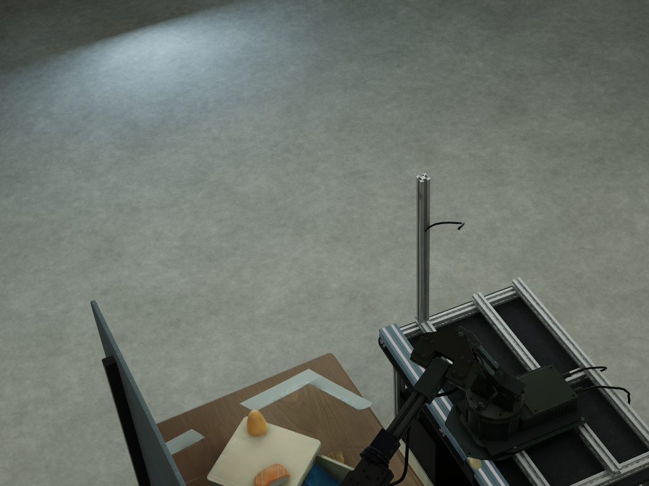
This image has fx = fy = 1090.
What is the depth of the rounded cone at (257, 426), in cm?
197.0
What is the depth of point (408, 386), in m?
2.111
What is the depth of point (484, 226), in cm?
338.9
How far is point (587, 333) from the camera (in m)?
3.034
